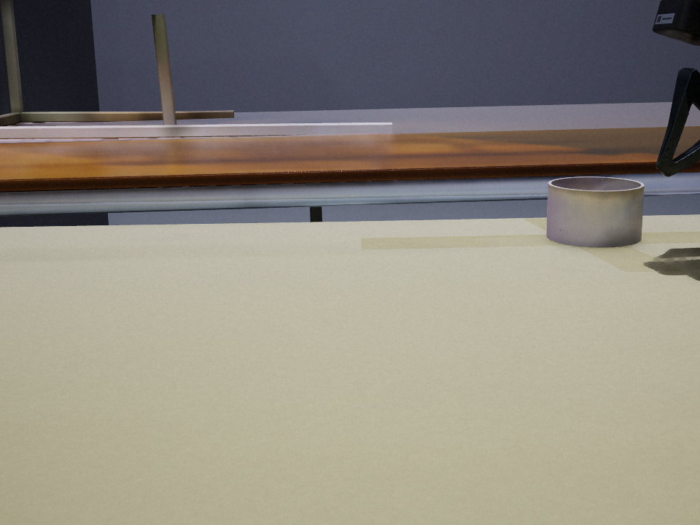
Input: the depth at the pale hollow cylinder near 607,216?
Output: 30.5 inches
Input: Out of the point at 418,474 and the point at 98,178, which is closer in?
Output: the point at 418,474
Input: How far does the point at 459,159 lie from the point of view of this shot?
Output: 54.5 inches
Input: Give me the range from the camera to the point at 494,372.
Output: 19.6 inches
